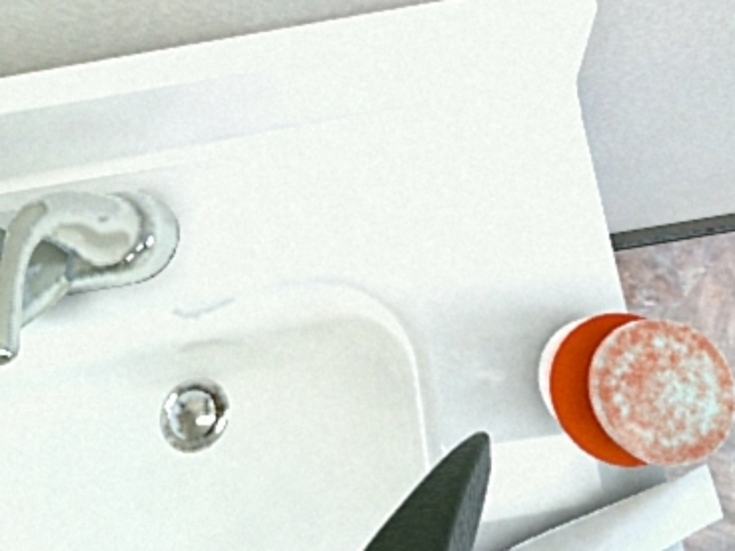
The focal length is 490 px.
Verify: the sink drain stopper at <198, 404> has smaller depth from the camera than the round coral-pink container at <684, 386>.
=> No.
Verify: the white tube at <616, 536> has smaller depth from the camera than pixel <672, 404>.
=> No.
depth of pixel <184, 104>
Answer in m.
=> Close to 0.264 meters.
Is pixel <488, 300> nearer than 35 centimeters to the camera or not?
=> Yes.
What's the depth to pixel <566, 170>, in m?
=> 0.257 meters, roughly.
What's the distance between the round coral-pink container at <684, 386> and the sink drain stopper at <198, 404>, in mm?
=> About 368 millimeters.
